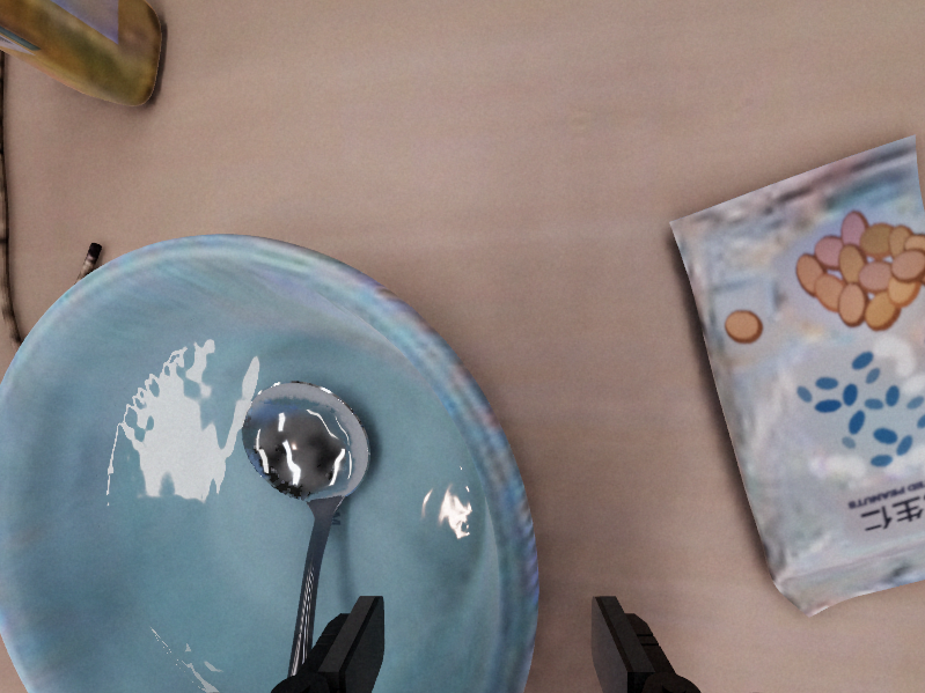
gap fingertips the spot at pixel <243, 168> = 28.0 centimetres.
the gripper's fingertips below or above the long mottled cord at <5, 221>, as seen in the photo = Below.
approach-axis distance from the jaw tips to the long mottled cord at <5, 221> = 17.5 centimetres.
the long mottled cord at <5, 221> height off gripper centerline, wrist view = Up: 17.3 centimetres.
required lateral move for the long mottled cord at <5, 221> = Left.
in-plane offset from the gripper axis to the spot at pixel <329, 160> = Left: 9.0 centimetres and up: 19.4 centimetres.
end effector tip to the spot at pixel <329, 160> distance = 25.0 centimetres.
